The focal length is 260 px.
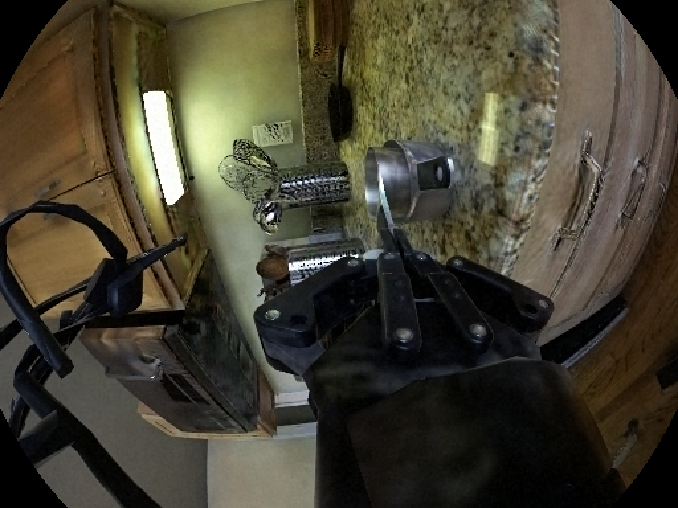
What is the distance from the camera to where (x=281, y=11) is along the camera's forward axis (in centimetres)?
46.5

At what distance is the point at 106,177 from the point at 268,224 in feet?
1.217

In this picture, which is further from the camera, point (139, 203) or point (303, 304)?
point (139, 203)

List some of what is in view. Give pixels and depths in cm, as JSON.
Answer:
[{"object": "silver measuring cup", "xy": [395, 204], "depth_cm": 21.0}, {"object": "brown wooden spoon", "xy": [264, 267], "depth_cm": 62.6}, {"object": "drawer", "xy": [613, 291], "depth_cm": 40.4}, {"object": "turner", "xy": [240, 146], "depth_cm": 57.8}, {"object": "silver utensil holder", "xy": [288, 201], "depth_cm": 63.2}]

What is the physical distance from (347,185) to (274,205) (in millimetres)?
205

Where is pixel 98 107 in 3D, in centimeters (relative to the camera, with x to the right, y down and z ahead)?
(-44.5, -27.1, 26.7)

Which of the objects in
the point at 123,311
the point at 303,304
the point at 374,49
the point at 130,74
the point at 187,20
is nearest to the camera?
the point at 123,311

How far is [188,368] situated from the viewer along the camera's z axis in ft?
1.955

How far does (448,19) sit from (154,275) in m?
0.681

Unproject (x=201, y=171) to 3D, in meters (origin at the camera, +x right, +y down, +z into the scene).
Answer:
(-0.423, -0.255, 0.685)

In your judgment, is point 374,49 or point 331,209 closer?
point 374,49

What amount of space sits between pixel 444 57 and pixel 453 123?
2.58 inches

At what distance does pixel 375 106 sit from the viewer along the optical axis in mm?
364

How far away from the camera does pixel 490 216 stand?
170 millimetres

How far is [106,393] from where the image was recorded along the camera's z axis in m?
0.936

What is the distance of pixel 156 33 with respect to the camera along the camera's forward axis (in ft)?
1.285

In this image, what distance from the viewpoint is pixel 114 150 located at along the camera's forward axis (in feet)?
1.104

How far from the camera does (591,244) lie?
23.0 centimetres
